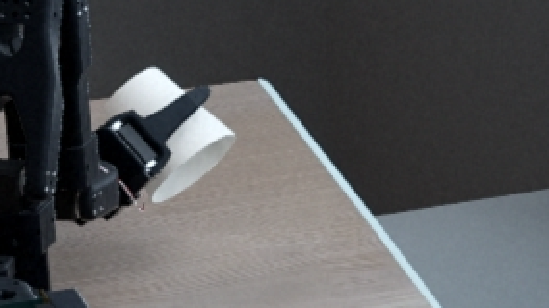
Where along the depth axis is pixel [197, 305], counting from the camera? Roughly is fine.
=> 2.0 metres
farther from camera: pixel [180, 120] or pixel [418, 31]?
=> pixel [418, 31]
Guess how far pixel [274, 104] is from the lens. Roughly is fine.
=> 2.4 metres
From this vantage point, how far off is pixel [451, 62]? Roughly is fine.
=> 3.6 metres
Which object, pixel [530, 179] or pixel [272, 274], has more distance to the camera?
=> pixel [530, 179]
I'm wondering how far pixel [274, 104] is from pixel [530, 179]. Roughly is fine.
=> 1.1 metres
Now find how far pixel [180, 120] is from pixel [451, 62]. Roughly is fine.
=> 1.6 metres
